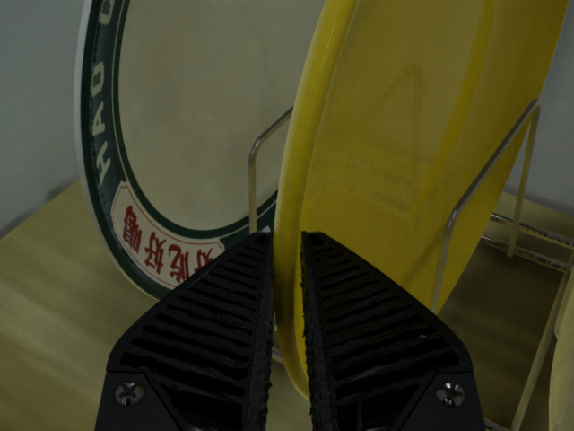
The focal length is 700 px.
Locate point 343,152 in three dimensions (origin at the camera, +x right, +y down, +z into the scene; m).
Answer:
(0.015, -0.017, 0.188)

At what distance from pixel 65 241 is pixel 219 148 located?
0.406 ft

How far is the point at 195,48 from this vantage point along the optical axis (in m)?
0.241

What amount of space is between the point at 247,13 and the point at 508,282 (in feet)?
0.546

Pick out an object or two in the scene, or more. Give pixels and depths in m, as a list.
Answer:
- wire plate rack (551, 325): 0.210 m

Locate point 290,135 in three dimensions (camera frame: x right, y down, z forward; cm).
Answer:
(0.1, -1.6, 13.7)

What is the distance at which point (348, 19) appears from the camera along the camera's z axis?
12.6 centimetres

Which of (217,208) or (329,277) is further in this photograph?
(217,208)

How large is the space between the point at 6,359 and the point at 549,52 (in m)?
0.262

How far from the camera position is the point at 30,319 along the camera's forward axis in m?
0.319

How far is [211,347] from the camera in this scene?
0.411 feet

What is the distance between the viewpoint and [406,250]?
0.267 metres

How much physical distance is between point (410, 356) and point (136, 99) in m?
0.136

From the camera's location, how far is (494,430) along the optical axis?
24.2 cm

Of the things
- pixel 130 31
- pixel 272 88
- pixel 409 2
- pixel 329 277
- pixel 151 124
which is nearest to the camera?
pixel 329 277

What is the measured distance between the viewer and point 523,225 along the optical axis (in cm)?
31.4

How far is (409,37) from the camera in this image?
0.198 metres

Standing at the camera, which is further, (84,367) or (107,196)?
(84,367)
